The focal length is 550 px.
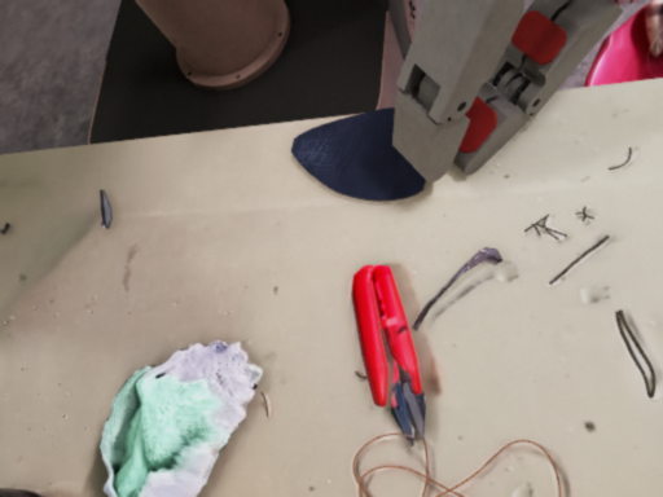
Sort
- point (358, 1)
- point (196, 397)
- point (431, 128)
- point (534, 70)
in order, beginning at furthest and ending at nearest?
point (358, 1)
point (196, 397)
point (534, 70)
point (431, 128)

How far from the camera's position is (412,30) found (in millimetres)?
977

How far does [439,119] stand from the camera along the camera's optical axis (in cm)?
28.1

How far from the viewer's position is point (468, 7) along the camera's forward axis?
24.5 centimetres

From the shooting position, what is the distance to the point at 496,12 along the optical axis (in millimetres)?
241

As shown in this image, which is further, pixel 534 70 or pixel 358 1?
pixel 358 1

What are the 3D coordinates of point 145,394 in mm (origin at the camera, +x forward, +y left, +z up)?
(345, 117, -92)

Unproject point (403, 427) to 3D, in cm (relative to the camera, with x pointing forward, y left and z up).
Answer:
(31.2, -4.1, -10.2)

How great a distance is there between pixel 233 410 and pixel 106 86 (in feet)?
2.449

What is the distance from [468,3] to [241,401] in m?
0.257

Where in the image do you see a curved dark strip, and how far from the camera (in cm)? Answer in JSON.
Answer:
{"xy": [487, 251], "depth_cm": 33.2}

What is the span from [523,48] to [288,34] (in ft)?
1.869

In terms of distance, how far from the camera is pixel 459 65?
0.852 feet

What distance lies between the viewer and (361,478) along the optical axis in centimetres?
31.2

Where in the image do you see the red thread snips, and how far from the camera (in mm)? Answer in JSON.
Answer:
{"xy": [382, 300], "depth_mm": 335}

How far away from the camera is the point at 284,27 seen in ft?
2.659

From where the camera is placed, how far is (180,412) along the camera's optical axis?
0.336 m

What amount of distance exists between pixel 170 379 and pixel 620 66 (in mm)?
572
